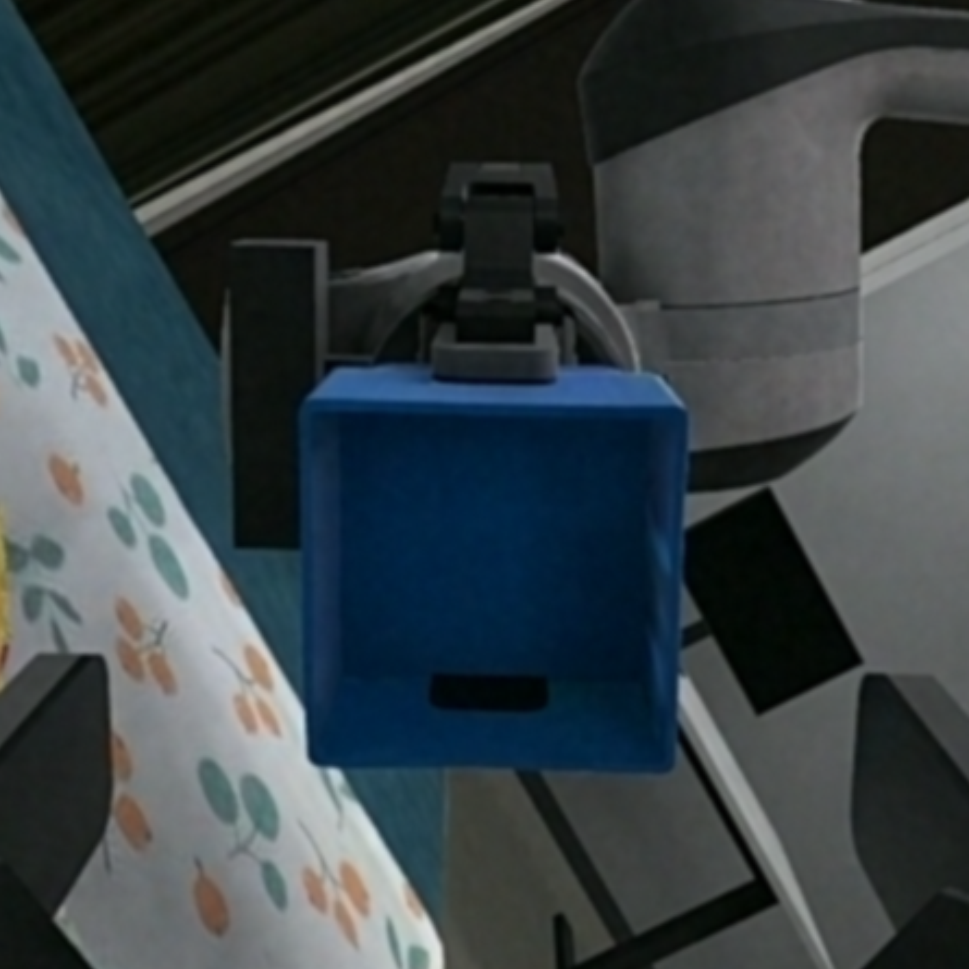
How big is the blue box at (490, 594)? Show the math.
True size ≈ 6.3 cm
Endpoints: (487, 768), (495, 385)
Size in pixels = √((495 - 487)² + (768 - 385)²) = 383 px
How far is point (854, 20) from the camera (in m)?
0.42
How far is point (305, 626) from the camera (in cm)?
20.5
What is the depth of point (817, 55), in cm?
42.1
